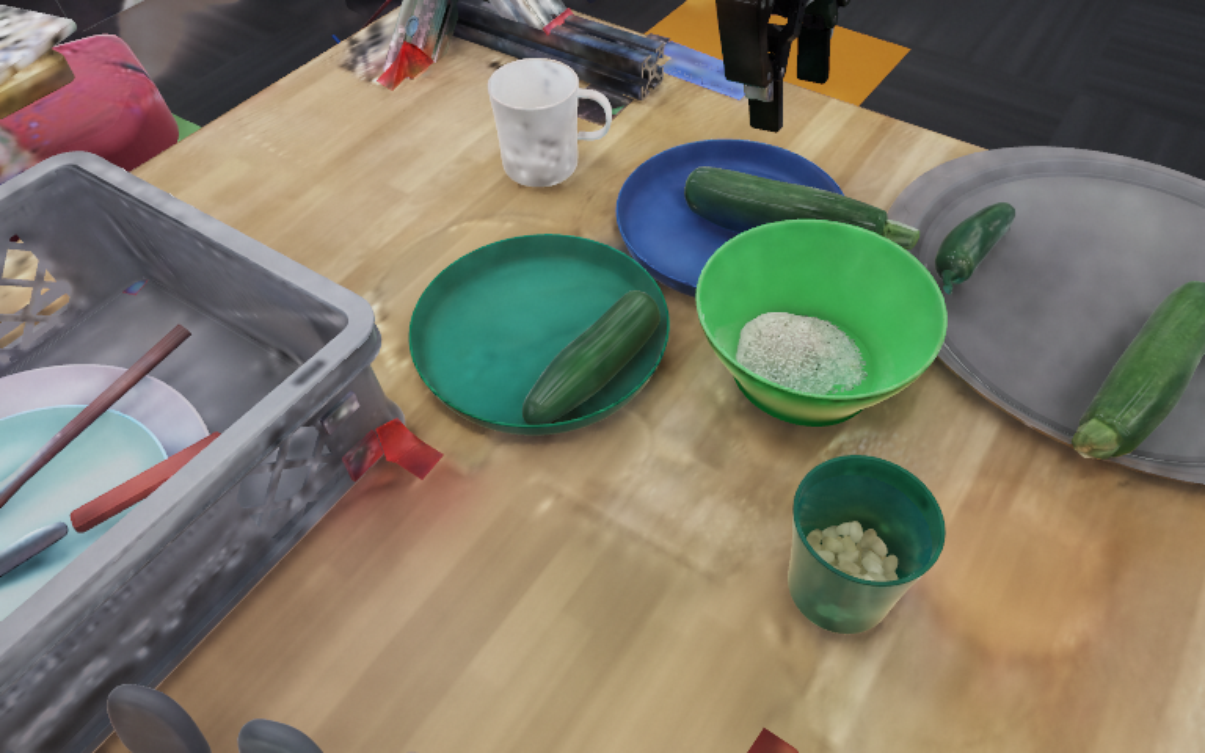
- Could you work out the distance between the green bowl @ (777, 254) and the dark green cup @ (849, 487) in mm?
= 199
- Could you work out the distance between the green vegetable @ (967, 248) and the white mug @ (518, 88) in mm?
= 381
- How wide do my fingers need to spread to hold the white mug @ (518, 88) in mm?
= 93
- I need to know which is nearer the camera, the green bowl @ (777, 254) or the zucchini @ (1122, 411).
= zucchini
